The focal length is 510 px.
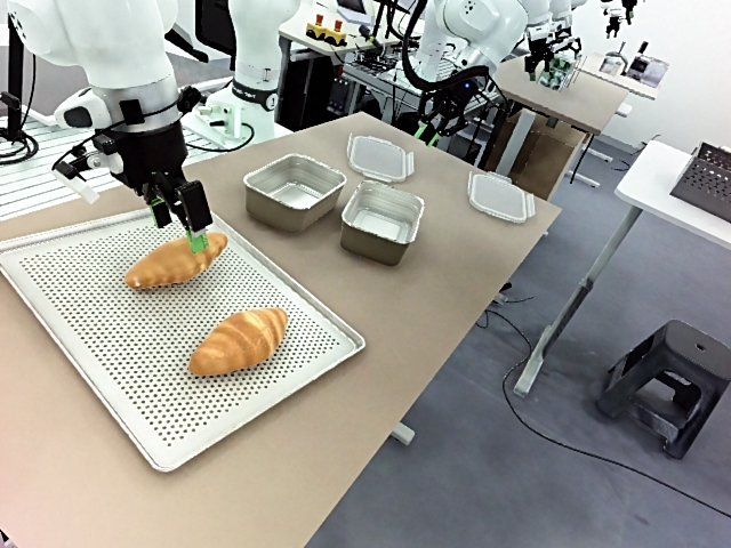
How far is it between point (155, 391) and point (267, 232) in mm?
366

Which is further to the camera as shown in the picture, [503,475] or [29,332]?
[503,475]

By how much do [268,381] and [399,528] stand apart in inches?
41.11

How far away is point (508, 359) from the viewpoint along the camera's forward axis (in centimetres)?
216.3

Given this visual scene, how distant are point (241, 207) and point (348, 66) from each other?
1.644 metres

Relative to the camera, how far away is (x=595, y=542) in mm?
1580

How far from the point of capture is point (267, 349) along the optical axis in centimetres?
61.8

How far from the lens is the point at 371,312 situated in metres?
0.771

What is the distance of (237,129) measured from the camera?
134.1 centimetres

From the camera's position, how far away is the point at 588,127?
6.648 feet

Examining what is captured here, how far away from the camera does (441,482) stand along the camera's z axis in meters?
1.606

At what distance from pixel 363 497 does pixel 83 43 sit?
4.444 ft

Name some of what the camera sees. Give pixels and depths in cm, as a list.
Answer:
- brown bread (184,263): 67.9 cm
- grey basket (704,187): 151.8 cm
- silver metal container (287,195): 97.1 cm
- silver perforated tray (98,384): 55.2 cm
- stool (705,361): 185.1 cm
- clear container lid (374,152): 122.2 cm

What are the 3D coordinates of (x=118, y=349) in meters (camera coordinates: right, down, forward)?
(-0.288, 0.088, 0.597)

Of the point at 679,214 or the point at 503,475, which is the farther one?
the point at 503,475

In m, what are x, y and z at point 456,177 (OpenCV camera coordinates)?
(0.224, -0.238, 1.261)

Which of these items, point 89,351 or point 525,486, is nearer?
point 89,351

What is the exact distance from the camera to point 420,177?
47.47 inches
